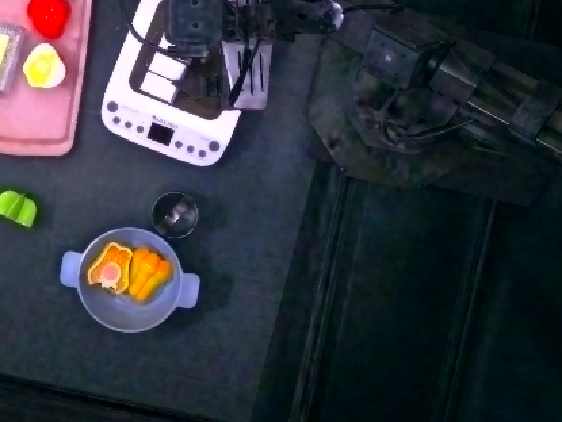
Please estimate how far pixel (469, 199) lies from the red tomato near (45, 11). I need it in cm.
Answer:
Roughly 53.8cm
how far between pixel (68, 315) and pixel (333, 167)
I need it in cm.
Answer:
Roughly 36.1cm
Could you estimate how far pixel (68, 315) is from the camera? I need it in cm.
Answer:
Roughly 103.7cm
Need depth of pixel (457, 355) from the camera. I need it in cm.
Answer:
Roughly 104.6cm
The red tomato near (45, 11) is how far from the camera? I need it in cm.
Answer:
Roughly 98.2cm
From where this photo was taken, how far away is pixel (469, 199)? I need it in cm.
Answer:
Roughly 104.8cm
I'd like the distance from the camera to pixel (125, 246). I need it in cm.
Answer:
Roughly 101.2cm
